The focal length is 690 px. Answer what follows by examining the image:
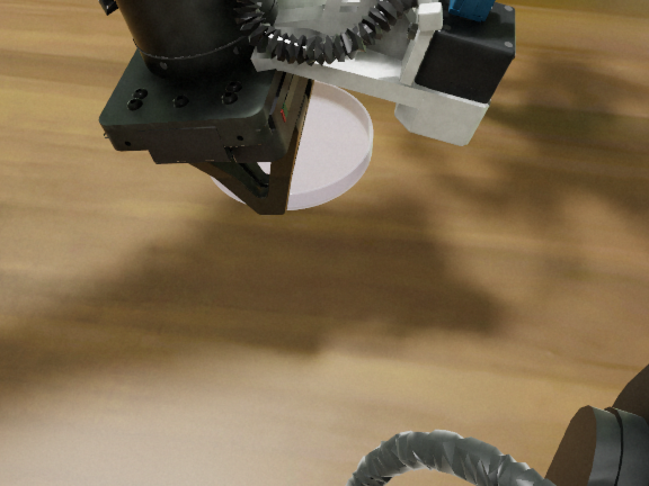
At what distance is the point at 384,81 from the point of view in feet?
0.82

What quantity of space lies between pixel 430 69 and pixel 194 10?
0.09 m

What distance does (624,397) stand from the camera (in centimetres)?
20.7

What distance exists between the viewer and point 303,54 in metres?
0.23

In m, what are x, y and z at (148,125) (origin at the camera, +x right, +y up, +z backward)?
(-0.063, 0.042, -0.243)

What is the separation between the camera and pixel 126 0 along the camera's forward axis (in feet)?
0.77

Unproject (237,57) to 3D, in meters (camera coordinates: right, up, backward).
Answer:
(-0.032, 0.068, -0.250)

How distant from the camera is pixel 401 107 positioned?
0.27 metres

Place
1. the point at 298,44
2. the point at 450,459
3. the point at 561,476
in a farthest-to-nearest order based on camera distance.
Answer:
the point at 298,44 > the point at 561,476 > the point at 450,459

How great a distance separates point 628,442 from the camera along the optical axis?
17.6 cm

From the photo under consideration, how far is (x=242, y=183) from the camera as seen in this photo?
32.3 centimetres

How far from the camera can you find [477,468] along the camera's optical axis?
155mm

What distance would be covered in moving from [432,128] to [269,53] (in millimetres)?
72

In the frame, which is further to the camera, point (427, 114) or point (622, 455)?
point (427, 114)

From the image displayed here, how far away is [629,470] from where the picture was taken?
6.81 inches

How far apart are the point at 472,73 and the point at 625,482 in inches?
5.57

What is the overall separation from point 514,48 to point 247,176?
138 millimetres

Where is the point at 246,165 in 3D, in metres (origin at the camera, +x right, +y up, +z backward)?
(-0.038, 0.037, -0.328)

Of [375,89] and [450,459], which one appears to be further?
[375,89]

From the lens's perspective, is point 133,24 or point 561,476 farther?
point 133,24

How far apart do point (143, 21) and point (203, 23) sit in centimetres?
2.2

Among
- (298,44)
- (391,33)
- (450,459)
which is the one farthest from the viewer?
(391,33)
